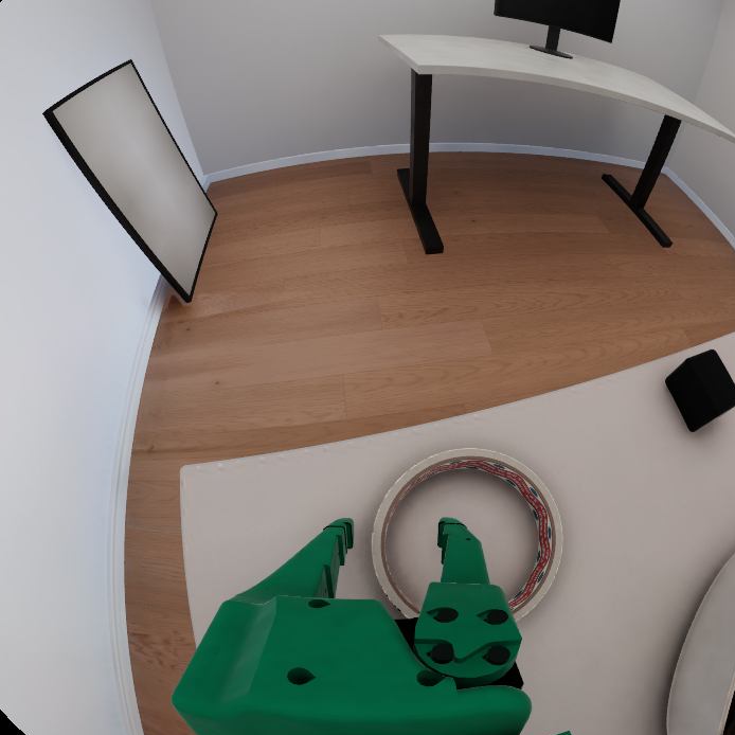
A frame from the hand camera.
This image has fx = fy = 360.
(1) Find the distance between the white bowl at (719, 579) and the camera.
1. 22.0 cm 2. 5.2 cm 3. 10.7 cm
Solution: 3
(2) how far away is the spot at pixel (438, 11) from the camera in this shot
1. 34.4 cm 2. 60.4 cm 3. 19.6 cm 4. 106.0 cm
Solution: 4
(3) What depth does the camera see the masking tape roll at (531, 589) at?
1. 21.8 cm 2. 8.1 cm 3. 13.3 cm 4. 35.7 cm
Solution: 3
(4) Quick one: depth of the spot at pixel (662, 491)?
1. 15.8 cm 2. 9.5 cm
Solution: 1
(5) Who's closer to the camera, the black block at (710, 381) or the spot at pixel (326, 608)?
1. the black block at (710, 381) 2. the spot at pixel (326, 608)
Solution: 2
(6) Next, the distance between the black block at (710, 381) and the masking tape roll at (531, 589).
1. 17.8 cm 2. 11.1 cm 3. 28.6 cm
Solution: 1
